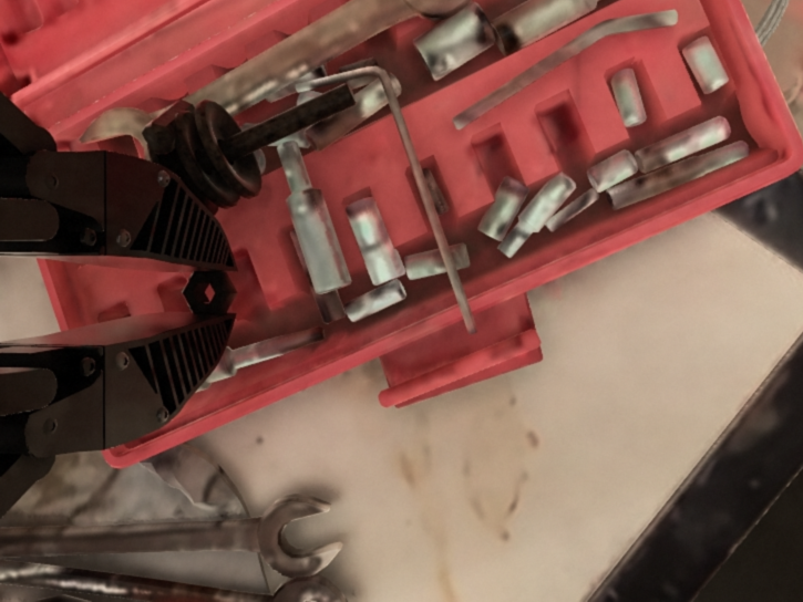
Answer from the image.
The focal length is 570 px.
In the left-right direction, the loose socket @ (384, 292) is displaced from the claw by 0.06 meters to the right.
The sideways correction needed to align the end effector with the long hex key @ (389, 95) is 0.06 meters to the right.
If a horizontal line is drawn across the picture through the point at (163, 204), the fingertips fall below it.
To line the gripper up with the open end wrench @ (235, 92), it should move 0.01 meters to the right and 0.07 meters up.
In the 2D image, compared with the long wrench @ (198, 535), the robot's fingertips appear higher.
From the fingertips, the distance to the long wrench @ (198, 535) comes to 0.09 meters.
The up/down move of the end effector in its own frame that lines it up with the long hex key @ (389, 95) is 0.06 meters up.
